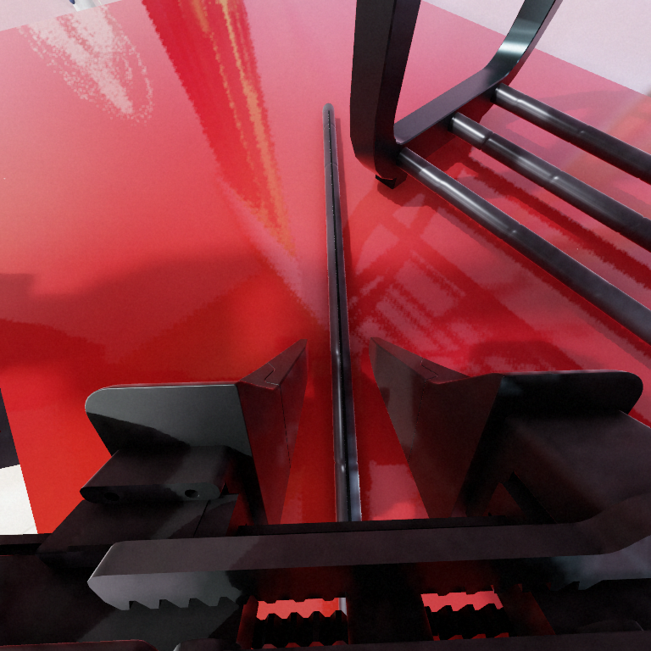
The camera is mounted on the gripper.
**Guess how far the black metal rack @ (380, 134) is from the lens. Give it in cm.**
Estimated at 11.3 centimetres.

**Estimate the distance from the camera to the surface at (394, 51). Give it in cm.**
About 8.6 centimetres.

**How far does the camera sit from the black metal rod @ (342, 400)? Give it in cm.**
Maybe 10.0 centimetres.

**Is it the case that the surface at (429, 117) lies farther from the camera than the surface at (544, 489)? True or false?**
true

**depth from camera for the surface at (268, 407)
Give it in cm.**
The camera is 5.1 centimetres from the surface at (268, 407).

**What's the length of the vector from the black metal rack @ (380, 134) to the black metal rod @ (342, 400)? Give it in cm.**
I'd say 14.4 centimetres.

